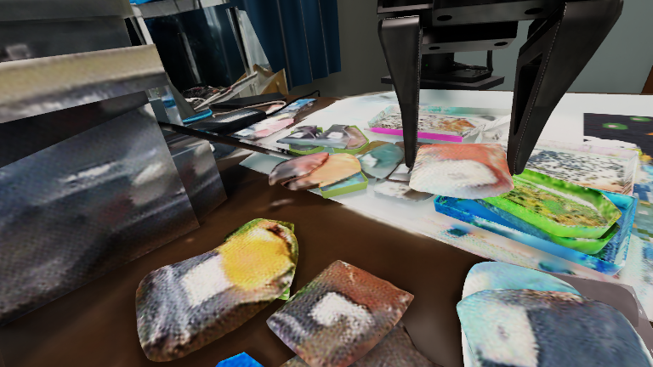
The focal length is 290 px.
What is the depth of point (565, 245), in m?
0.164
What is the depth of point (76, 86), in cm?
13.6
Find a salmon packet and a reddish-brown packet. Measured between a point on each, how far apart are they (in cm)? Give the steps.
Salmon packet: pixel (437, 165), depth ~ 16.4 cm
Reddish-brown packet: pixel (329, 310), depth ~ 15.0 cm
Gap in the image plane ~ 9.9 cm
Depth gap = 16.4 - 15.0 = 1.4 cm
Straight-line distance = sqrt(gap in the image plane**2 + depth gap**2) = sqrt(9.9**2 + 1.4**2) = 10.0 cm
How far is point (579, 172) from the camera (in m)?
0.237
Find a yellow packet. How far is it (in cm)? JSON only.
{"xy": [228, 279], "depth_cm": 17.0}
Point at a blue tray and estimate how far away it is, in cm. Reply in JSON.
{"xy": [613, 252], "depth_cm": 16.4}
